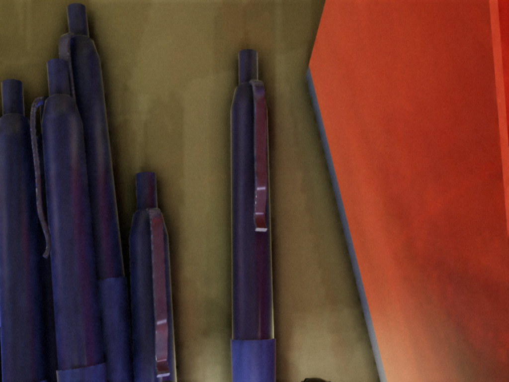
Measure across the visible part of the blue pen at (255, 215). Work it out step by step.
Physical span ~ 1.1 cm
Edges: (231, 215), (270, 215)
Span in the image = 270 - 231 = 39 px
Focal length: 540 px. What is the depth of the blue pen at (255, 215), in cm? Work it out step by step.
Depth = focal length * physical span / span in the image = 540 * 1.1 / 39 = 15.2 cm
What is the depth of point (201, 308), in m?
0.16
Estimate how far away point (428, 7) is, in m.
0.08
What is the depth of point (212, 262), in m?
0.16
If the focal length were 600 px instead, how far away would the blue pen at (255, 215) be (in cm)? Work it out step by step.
Depth = focal length * physical span / span in the image = 600 * 1.1 / 39 = 16.9 cm
